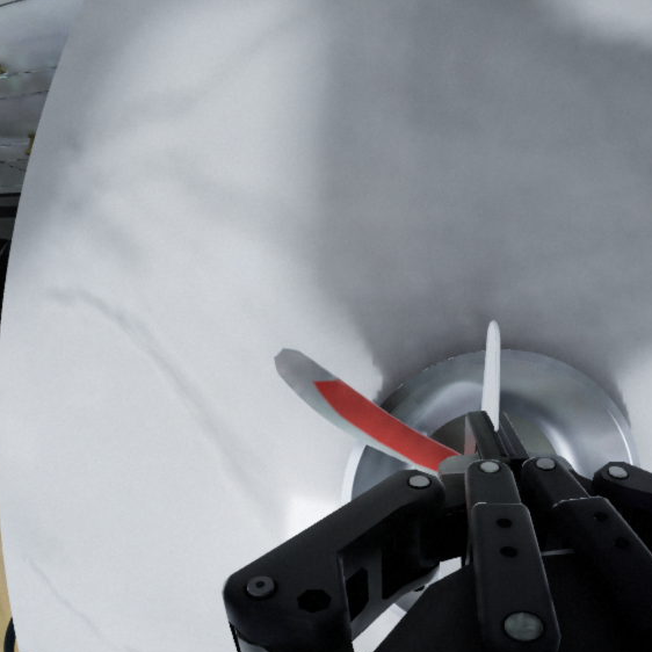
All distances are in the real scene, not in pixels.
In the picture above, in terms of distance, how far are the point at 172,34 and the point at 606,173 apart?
0.233 metres

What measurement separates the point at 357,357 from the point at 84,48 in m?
0.241

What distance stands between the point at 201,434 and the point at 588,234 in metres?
0.205

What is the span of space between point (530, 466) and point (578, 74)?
206 millimetres

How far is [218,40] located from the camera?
0.236 m

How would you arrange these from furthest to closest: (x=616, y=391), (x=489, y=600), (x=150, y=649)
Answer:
(x=150, y=649) → (x=616, y=391) → (x=489, y=600)

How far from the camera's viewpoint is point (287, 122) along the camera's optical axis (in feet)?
0.756

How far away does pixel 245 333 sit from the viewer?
0.231 m

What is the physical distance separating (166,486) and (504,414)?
16.9 cm

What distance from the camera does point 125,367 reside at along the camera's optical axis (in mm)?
239

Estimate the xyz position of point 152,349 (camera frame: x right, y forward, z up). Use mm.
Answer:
(-84, 237, -9)

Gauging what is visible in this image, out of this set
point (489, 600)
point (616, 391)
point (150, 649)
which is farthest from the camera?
point (150, 649)

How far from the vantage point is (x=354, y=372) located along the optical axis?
0.225 meters

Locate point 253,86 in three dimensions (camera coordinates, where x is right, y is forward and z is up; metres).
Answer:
(-0.038, 0.233, 0.119)

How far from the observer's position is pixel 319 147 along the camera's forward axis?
228mm

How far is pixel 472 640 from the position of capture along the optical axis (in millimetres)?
65

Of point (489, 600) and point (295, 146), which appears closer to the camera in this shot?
point (489, 600)

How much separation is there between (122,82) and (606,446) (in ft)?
0.986

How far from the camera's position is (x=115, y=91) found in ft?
0.798

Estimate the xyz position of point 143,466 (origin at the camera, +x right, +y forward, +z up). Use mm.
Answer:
(-94, 238, -67)

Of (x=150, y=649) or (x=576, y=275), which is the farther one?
(x=150, y=649)

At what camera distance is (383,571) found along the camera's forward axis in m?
0.112

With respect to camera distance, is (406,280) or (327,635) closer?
(327,635)
